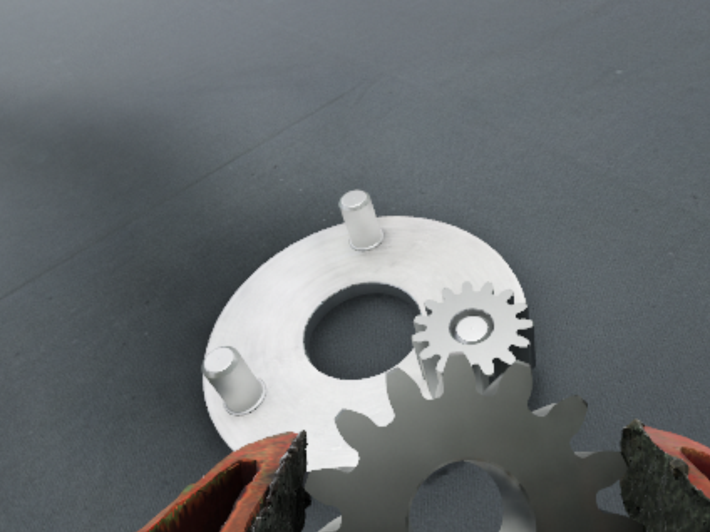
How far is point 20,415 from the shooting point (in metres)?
0.275

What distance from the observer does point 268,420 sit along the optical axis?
230 millimetres

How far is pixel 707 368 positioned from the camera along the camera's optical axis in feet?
0.676

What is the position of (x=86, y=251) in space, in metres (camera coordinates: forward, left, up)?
(0.349, 0.148, 0.008)

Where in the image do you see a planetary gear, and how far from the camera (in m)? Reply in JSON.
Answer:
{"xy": [511, 449], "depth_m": 0.073}

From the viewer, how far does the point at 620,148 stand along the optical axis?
300mm

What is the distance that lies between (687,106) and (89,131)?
0.394 metres

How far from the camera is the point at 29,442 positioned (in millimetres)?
264

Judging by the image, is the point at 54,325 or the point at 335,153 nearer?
the point at 54,325

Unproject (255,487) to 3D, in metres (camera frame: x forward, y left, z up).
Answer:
(0.068, 0.011, -0.025)

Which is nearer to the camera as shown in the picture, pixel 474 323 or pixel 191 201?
pixel 474 323

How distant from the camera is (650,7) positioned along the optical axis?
0.390 m

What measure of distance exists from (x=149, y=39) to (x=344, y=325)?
15.76 inches

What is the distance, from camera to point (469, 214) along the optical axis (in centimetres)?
29.3

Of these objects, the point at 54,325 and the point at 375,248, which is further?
the point at 54,325

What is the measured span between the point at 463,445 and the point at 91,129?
0.444 m

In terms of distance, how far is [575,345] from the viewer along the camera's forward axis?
8.95 inches

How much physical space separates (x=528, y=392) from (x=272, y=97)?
381mm
